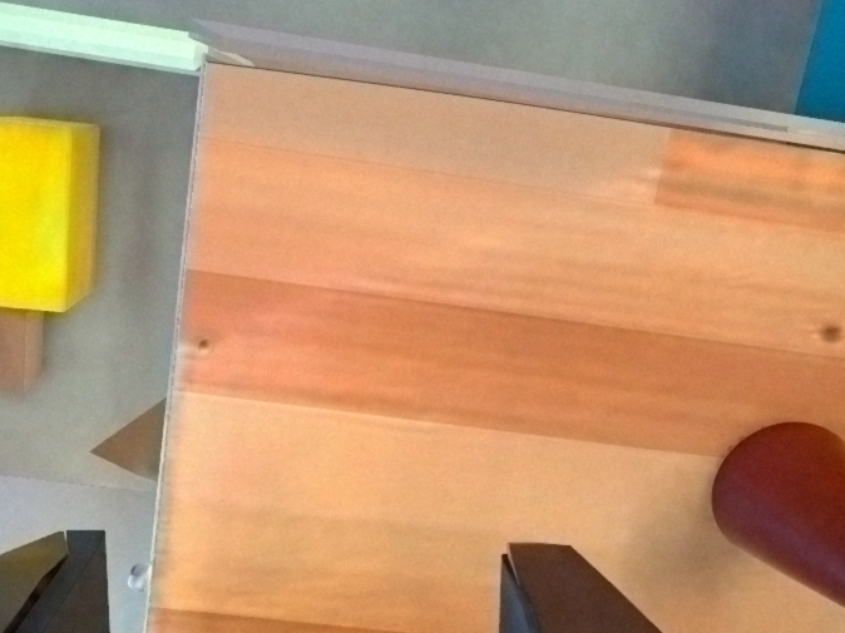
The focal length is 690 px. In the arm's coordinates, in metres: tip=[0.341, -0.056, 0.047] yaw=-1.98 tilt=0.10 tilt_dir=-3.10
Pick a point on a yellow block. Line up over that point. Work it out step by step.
Yellow block: pixel (33, 169)
Where the gripper would land: (315, 397)
Error right in the picture ≈ -0.089 m
Error up in the picture ≈ 0.050 m
Picture right, in the arm's axes = (cos(yaw), sin(yaw)) = (cos(-1.98), sin(-1.98)) = (-0.398, -0.917)
Picture up, in the arm's axes = (-sin(yaw), cos(yaw)) = (0.917, -0.398)
Move = error right × picture right + error up × picture up = -0.089 × (-0.398, -0.917) + 0.050 × (0.917, -0.398) = (0.081, 0.062) m
Goal = tip + move = (0.341, -0.056) + (0.081, 0.062) = (0.422, 0.006) m
Length of the move = √(0.081² + 0.062²) = 0.102 m
Already lined up (within 0.02 m)? 0.102 ≥ 0.02, so no
